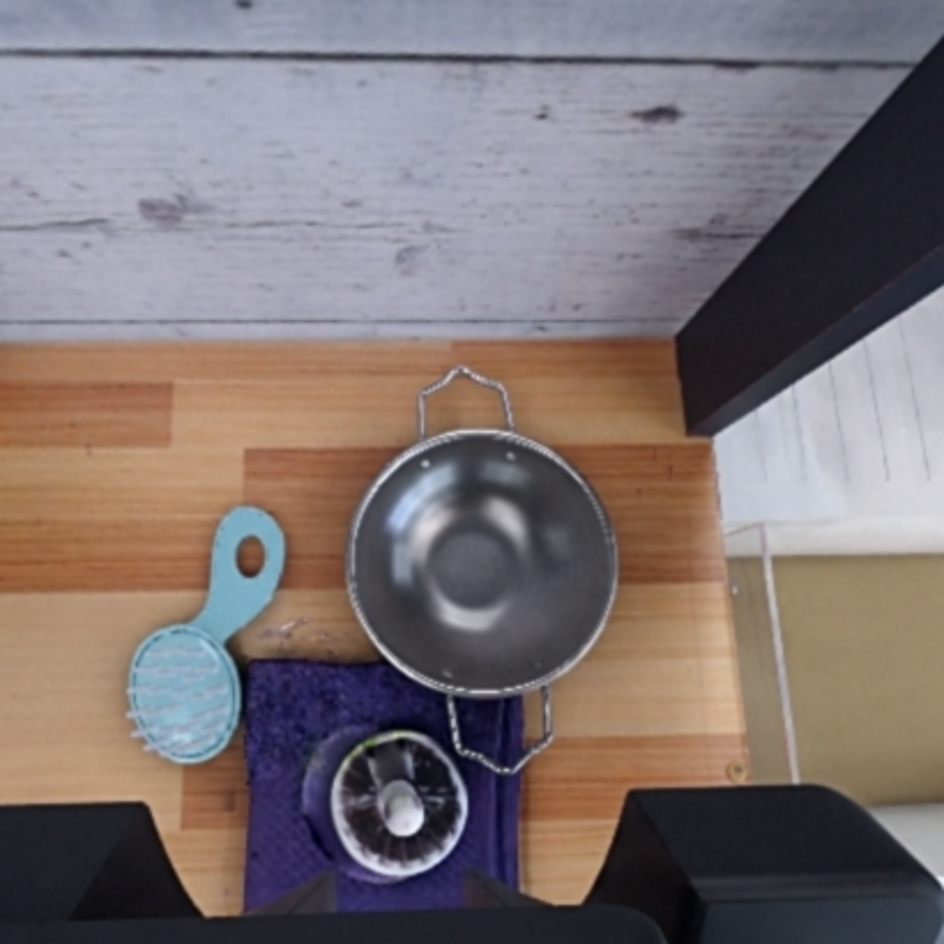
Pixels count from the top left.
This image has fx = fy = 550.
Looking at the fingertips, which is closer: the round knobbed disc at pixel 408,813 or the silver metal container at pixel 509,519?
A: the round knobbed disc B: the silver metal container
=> A
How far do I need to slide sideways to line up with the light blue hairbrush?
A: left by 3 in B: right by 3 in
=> A
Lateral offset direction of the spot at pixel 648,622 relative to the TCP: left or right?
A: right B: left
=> A
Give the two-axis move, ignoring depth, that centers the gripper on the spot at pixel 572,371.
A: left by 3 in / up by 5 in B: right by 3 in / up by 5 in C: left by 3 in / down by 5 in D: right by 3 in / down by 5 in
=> B
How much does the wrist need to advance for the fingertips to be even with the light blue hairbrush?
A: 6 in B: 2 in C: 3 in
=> C
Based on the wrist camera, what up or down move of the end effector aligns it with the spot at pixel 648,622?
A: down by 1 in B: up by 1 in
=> B
